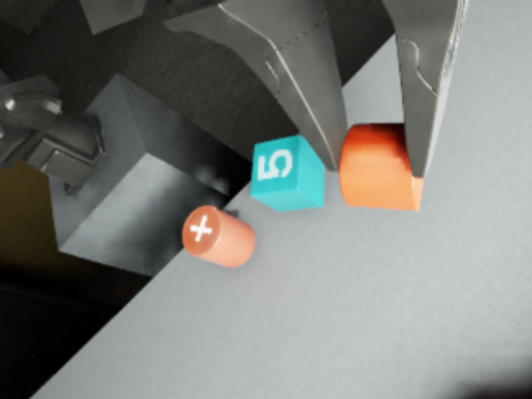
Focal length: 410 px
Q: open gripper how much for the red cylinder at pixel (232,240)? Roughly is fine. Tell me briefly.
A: About 3cm, judging by the image.
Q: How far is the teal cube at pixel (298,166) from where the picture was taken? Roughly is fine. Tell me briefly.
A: Around 20cm.
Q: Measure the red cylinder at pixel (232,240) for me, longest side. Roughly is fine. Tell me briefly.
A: Approximately 4cm.
